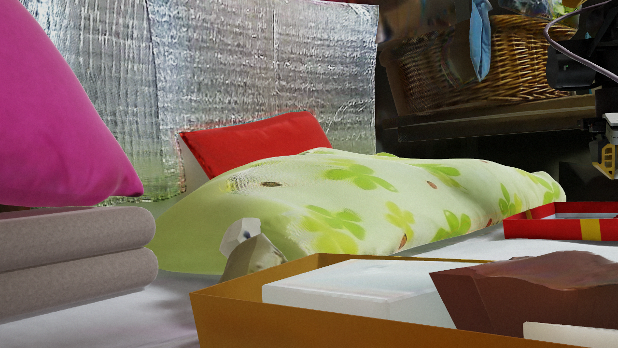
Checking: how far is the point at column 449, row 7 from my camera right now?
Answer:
The point at column 449, row 7 sits about 198 cm away.
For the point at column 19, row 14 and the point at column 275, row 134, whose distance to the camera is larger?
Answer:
The point at column 275, row 134, by depth.
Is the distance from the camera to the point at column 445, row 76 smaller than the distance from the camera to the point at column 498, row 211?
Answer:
No.
